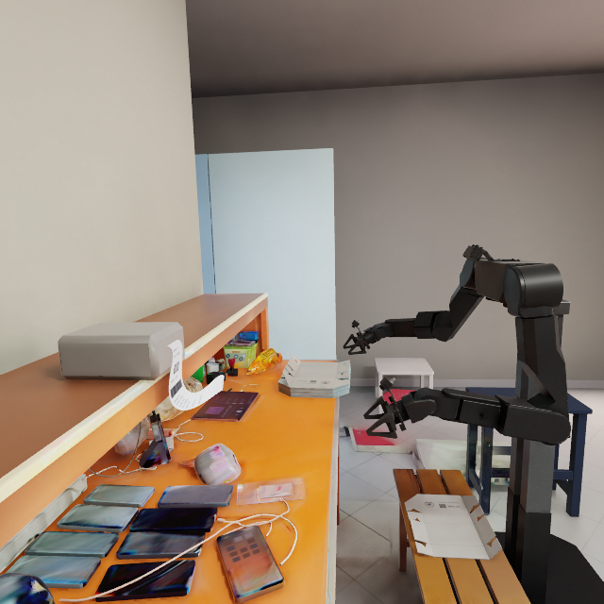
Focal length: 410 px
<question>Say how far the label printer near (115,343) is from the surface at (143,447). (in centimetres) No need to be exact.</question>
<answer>59</answer>
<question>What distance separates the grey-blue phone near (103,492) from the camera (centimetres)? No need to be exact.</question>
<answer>100</answer>
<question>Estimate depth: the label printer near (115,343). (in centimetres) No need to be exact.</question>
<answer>77</answer>
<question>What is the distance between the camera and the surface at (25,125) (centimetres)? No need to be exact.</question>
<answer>92</answer>
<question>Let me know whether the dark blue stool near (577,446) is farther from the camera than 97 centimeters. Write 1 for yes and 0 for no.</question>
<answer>1</answer>
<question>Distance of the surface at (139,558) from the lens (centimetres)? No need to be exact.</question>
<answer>79</answer>
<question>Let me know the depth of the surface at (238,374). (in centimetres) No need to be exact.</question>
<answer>189</answer>
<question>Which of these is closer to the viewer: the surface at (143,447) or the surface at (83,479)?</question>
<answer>surface at (83,479)</answer>
